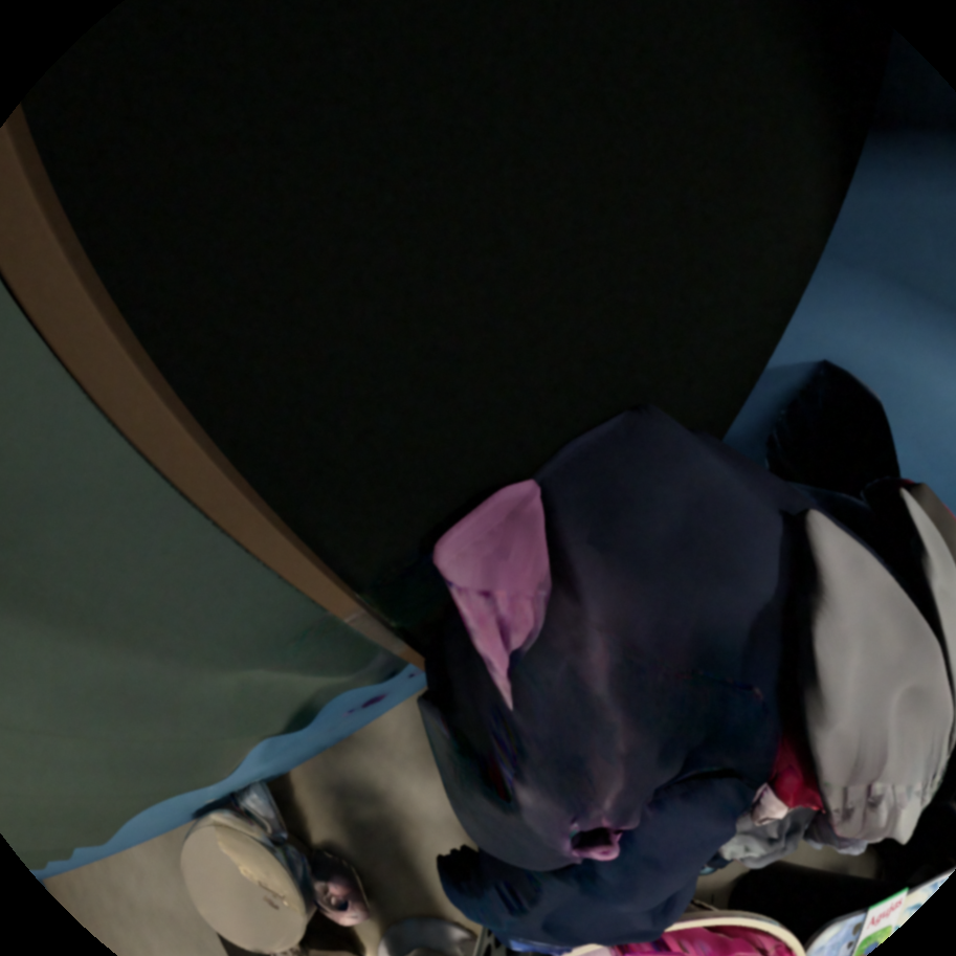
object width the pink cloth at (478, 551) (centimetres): 6.4
